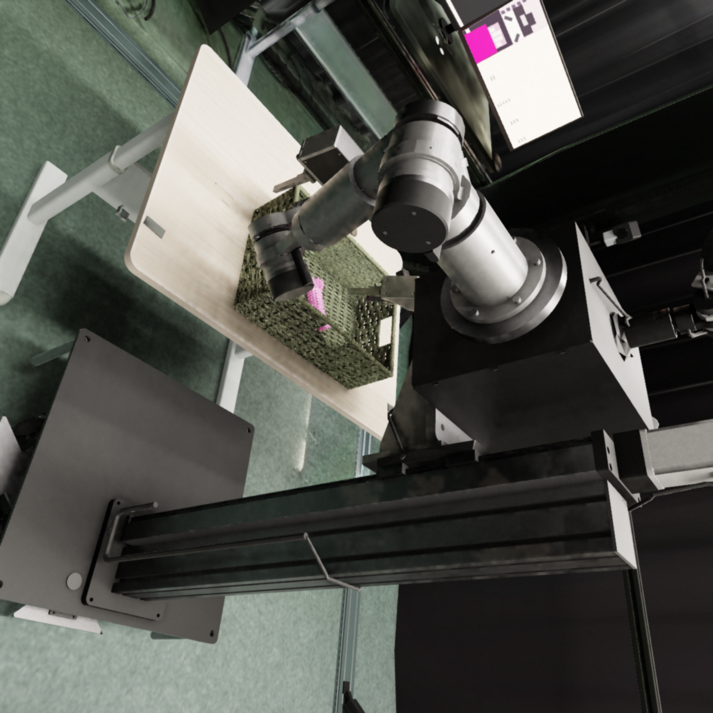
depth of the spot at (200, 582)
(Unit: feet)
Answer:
About 3 feet.
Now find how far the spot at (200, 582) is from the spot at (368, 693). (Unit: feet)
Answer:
approx 5 feet
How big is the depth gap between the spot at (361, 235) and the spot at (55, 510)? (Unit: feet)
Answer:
The spot at (361, 235) is 2 feet farther back.
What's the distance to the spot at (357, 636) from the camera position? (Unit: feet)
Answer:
I'd say 7 feet.
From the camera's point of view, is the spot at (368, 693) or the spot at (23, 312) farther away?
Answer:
Farther: the spot at (368, 693)
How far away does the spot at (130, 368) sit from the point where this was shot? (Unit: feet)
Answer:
Roughly 4 feet.
